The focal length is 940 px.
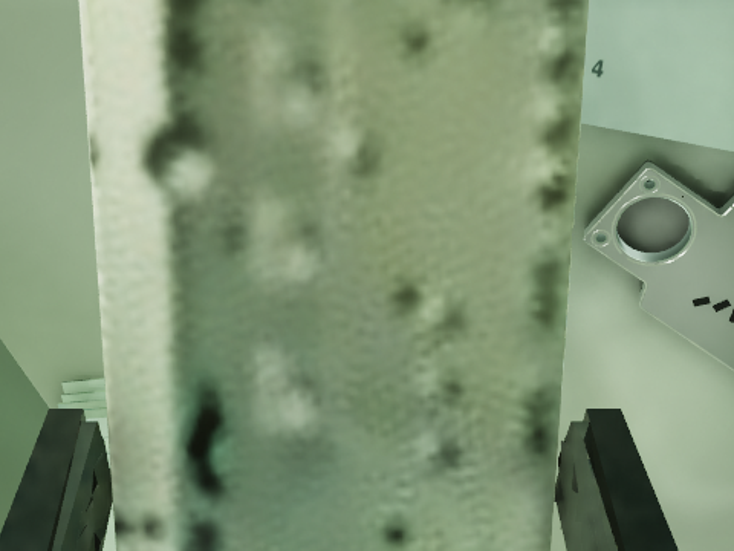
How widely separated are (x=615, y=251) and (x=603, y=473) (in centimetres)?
25.6

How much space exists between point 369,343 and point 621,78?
0.804ft

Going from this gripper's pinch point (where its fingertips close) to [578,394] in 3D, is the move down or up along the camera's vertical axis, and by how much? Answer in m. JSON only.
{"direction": "down", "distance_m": 0.027}

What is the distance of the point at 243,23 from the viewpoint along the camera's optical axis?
0.11m

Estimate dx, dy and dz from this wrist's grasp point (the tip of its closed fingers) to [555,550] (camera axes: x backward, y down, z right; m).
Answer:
(-0.326, 0.106, 0.093)

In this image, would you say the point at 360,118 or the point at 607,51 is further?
the point at 607,51

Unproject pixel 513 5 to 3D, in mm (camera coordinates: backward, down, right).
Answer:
(-111, -31, 17)

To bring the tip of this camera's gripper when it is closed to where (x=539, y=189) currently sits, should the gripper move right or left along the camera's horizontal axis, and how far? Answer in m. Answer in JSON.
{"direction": "right", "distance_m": 0.025}

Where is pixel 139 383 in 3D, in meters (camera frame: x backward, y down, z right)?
(-0.119, 0.014, -0.029)

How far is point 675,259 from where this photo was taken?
14.01 inches

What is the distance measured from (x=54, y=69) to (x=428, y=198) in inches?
12.01

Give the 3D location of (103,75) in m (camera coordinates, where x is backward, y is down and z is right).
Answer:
(-0.111, -0.024, -0.031)

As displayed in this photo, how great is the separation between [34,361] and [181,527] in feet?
1.19

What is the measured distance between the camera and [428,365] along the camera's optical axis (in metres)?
0.12

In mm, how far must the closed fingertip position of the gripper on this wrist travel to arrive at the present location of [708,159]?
263

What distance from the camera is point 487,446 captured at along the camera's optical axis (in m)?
0.12

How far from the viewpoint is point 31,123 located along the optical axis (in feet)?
1.29

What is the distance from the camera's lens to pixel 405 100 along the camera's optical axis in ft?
0.37

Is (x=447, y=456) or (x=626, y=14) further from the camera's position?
(x=626, y=14)

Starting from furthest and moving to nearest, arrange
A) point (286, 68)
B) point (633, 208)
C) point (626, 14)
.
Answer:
point (633, 208) → point (626, 14) → point (286, 68)

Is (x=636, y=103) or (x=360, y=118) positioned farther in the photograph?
(x=636, y=103)

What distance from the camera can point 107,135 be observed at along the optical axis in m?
0.11

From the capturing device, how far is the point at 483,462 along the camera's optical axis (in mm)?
123

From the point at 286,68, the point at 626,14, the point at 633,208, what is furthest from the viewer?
the point at 633,208

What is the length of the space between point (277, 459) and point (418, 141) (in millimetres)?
44

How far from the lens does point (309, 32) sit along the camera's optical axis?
11.1cm
